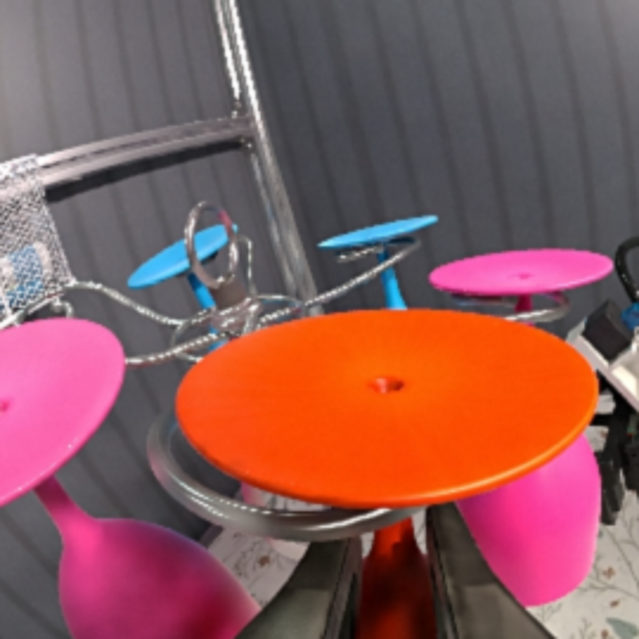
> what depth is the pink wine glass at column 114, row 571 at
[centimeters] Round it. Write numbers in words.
Ten centimetres.
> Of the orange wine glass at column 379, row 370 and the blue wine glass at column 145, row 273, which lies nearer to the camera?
The orange wine glass.
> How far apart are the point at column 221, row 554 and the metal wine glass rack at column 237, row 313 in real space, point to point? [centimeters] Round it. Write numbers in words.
Forty-two centimetres.
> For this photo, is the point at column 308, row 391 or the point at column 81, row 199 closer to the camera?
The point at column 308, row 391.
